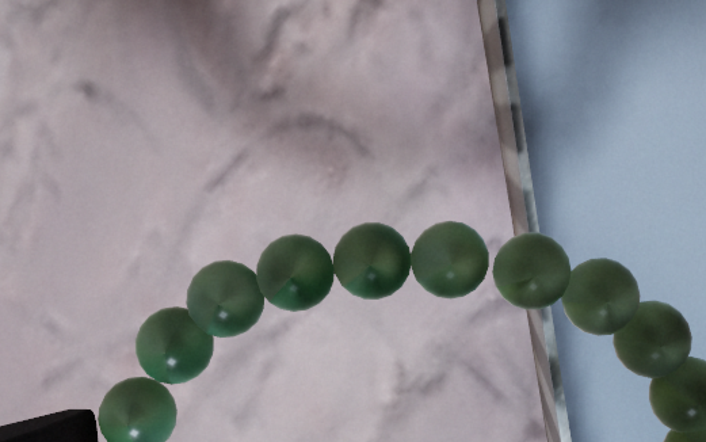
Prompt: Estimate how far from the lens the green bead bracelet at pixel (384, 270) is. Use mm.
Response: 113 millimeters

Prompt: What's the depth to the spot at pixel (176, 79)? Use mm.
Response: 185 millimeters

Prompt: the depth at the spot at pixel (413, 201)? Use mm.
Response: 185 millimeters

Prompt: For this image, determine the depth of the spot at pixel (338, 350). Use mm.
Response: 188 millimeters

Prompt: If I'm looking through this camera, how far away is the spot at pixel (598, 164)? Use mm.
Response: 181 millimeters

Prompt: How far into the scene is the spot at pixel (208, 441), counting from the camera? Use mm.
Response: 190 millimeters

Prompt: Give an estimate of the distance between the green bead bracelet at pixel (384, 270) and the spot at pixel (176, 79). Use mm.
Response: 83 millimeters

